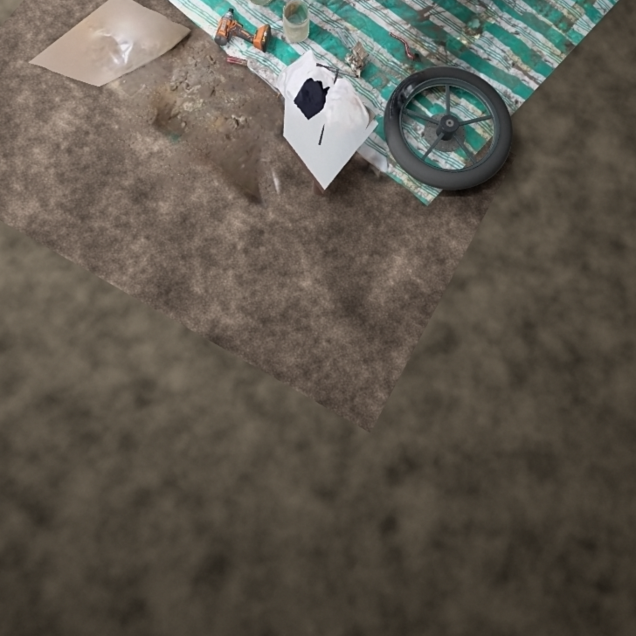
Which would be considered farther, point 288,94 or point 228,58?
point 228,58

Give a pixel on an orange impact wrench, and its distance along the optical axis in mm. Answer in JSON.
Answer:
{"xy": [223, 35], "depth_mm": 2394}

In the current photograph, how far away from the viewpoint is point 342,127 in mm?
2214

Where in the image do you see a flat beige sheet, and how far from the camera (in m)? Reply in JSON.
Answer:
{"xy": [134, 31], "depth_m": 2.427}

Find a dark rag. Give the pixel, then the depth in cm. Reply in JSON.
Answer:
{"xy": [307, 94], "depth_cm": 222.7}

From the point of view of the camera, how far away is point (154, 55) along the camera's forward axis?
2.419 m

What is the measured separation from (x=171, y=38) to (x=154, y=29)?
3.19 inches

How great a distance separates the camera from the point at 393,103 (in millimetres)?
2339

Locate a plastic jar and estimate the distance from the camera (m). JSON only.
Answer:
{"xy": [300, 11], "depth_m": 2.417}

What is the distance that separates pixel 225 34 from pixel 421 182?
1.019 m

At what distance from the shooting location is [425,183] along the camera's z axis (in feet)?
7.654

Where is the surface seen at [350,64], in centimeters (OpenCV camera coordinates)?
(13.7, -107.9, 240.6)

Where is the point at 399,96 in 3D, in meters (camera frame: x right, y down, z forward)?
(0.334, -0.920, 2.346)

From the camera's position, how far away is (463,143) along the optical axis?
7.718 feet

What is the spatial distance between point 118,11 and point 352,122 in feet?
3.675

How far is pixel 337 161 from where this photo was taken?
86.68 inches

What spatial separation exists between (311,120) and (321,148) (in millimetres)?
121

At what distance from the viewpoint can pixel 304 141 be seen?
2208 mm

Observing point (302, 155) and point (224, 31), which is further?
point (224, 31)

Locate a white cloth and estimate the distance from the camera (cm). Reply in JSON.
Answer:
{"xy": [344, 104], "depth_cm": 221.8}

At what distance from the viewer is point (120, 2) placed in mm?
2447

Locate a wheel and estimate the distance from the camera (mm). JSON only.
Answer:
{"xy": [438, 127], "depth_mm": 2372}

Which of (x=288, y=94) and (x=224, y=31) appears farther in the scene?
(x=224, y=31)
